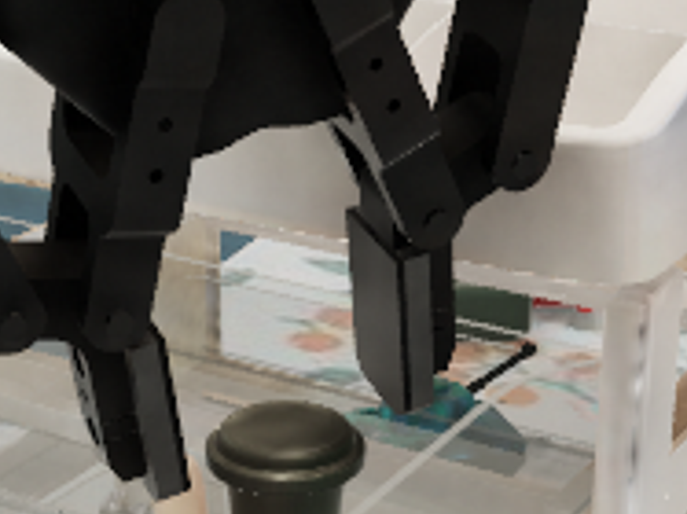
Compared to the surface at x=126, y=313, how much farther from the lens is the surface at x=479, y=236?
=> 2.4 inches.
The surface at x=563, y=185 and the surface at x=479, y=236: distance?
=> 0.9 inches.
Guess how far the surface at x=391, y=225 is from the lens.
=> 13.8 inches.
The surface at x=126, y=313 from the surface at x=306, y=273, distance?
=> 23.1 inches.
